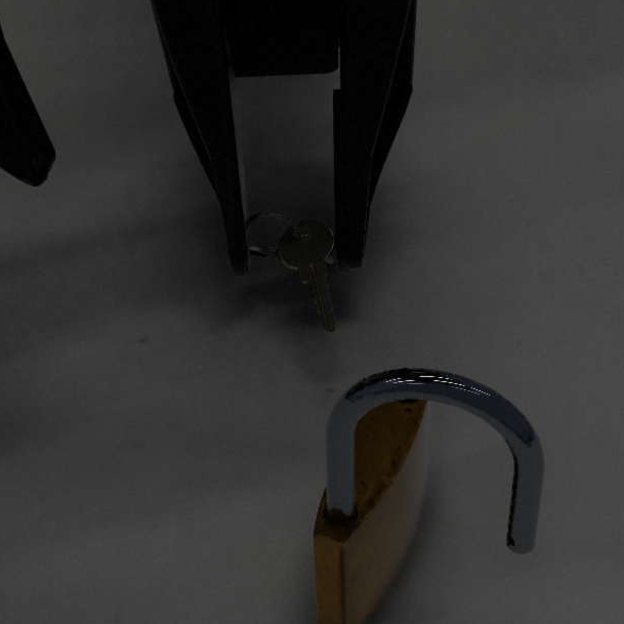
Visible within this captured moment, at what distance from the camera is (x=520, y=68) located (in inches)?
24.75

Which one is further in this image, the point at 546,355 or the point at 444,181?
the point at 444,181

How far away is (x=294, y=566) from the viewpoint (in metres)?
0.445

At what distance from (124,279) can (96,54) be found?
0.147 metres

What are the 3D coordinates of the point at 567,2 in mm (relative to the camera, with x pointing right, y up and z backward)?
(115, 140, -664)

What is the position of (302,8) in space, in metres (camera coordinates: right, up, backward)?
(-0.003, 0.103, -0.499)

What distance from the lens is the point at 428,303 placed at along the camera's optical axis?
1.725 feet

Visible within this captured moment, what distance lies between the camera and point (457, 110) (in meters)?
0.608

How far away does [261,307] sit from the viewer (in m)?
0.527

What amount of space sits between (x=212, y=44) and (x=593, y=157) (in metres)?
0.185

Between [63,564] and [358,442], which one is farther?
[63,564]

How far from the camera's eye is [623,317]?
51.8 cm

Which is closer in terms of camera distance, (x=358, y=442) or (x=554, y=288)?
(x=358, y=442)

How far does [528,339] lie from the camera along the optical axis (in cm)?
51.1

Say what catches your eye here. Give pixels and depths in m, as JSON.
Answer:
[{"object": "large brass padlock", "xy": [370, 417], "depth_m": 0.420}]

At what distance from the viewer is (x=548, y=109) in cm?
60.7

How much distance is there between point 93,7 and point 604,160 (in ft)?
0.807

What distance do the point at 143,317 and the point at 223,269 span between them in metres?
0.037
